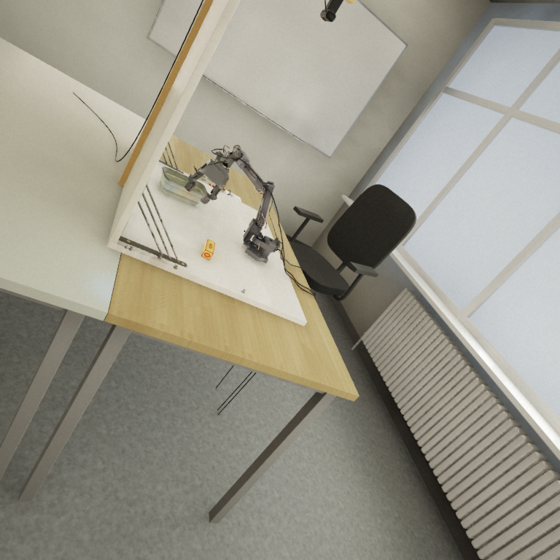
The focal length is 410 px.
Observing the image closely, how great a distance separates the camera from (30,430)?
1.326 m

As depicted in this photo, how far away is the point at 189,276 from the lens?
111.6 cm

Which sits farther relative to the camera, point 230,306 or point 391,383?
point 391,383

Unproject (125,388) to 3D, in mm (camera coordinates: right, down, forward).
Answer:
(-625, 437, 1671)

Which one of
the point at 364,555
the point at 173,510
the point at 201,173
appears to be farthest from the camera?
the point at 364,555

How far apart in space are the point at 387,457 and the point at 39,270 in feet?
6.965

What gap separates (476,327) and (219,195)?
168.6 centimetres

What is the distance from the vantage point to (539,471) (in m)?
1.820

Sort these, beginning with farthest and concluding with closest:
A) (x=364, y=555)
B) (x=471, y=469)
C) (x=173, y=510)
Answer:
(x=471, y=469), (x=364, y=555), (x=173, y=510)

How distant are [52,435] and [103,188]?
706mm

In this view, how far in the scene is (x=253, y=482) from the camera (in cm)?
134.4

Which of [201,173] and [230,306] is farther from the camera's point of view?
[201,173]

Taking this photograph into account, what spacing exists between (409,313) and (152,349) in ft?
5.592

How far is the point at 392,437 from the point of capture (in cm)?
253.1

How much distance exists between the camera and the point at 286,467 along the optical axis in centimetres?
183.6

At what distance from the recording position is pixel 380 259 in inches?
105.20

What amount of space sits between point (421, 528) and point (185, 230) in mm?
1838

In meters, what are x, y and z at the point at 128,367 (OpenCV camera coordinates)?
(-0.645, 0.375, 1.767)

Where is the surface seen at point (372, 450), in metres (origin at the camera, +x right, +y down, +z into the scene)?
(0.512, 0.950, 2.302)

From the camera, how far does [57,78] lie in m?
1.836

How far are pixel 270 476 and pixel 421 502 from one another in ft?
3.178

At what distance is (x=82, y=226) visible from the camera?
1.029 metres
